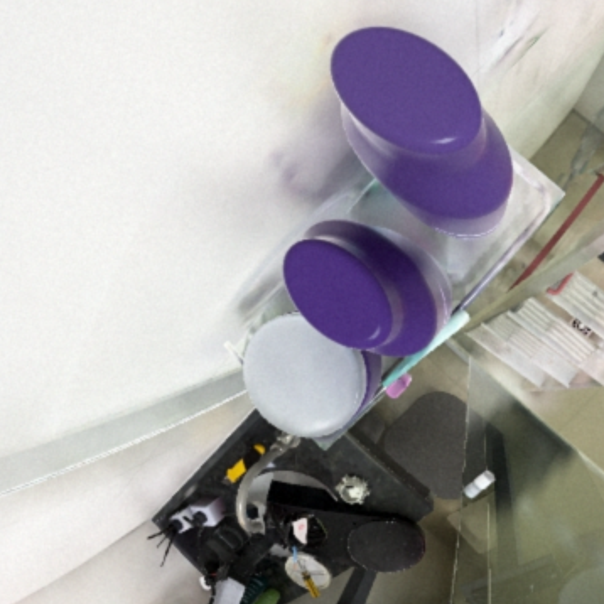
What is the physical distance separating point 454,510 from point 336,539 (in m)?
1.097

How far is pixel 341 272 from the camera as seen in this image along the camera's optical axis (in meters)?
0.143

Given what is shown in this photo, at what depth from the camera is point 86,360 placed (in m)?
0.225

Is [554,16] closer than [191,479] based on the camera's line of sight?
Yes

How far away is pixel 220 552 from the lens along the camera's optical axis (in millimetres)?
905

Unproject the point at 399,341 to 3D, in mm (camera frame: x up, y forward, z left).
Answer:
(-16, 162, -38)

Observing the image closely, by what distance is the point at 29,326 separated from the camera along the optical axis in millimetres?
165

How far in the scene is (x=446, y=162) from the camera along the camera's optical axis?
10.0 centimetres

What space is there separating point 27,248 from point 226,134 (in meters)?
0.096

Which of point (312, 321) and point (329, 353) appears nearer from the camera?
point (312, 321)

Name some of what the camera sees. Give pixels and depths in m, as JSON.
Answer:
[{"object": "purple toiletry bottle", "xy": [377, 272], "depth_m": 0.147}, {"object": "glass shower door", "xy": [532, 517], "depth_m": 0.659}, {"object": "purple-capped bottle", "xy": [432, 134], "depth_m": 0.090}]

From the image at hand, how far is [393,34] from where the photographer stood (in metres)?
0.091

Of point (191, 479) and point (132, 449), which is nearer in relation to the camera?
point (132, 449)

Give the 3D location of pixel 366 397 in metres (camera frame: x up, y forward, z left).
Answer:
(-0.072, 0.303, -0.046)

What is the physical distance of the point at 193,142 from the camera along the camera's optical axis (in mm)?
158

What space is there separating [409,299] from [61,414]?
0.237 meters

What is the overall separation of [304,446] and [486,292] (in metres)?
1.069

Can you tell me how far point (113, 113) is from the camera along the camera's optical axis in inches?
4.69
